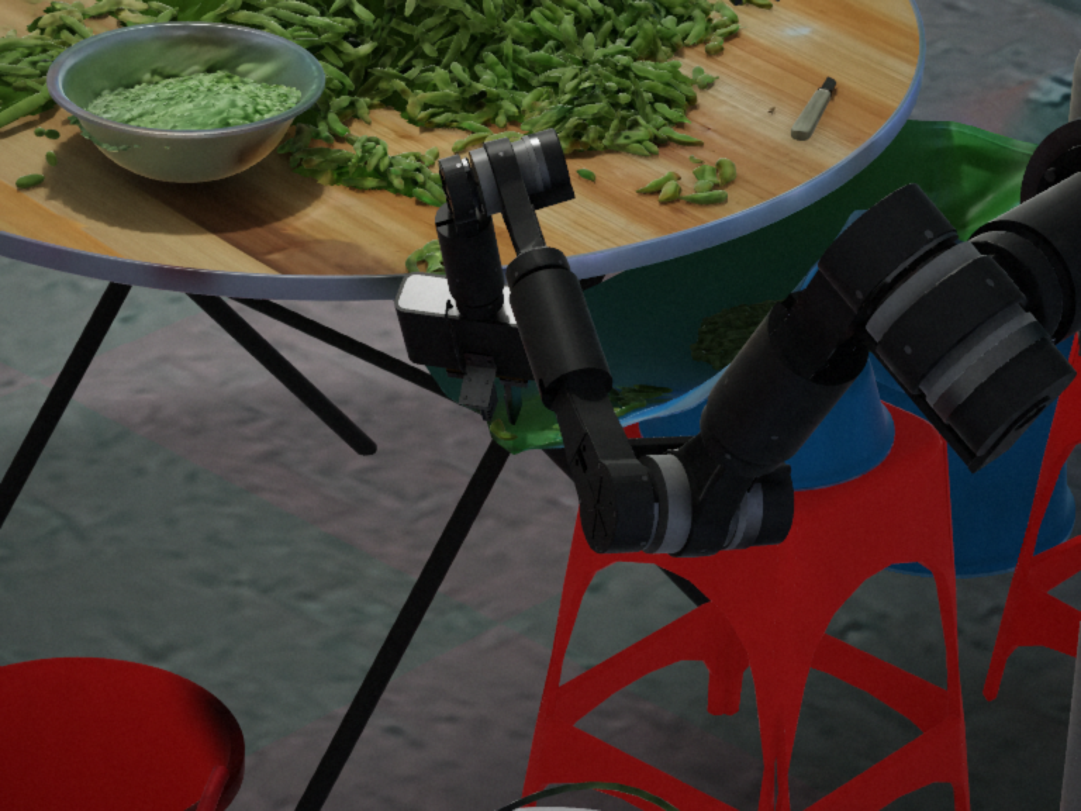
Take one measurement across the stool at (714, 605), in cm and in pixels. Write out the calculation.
Real size ~ 38.6 cm
Opposite edges: (560, 605), (956, 605)
Size in pixels = 956 - 560 = 396 px
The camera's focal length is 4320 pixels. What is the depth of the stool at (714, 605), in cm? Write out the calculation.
Distance from the camera = focal length * real size / size in pixels = 4320 * 38.6 / 396 = 421.1 cm
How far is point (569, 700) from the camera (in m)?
4.284
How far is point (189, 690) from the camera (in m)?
3.882
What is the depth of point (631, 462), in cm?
339.4
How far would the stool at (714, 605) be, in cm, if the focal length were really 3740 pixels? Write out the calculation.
Distance from the camera = focal length * real size / size in pixels = 3740 * 38.6 / 396 = 364.6 cm
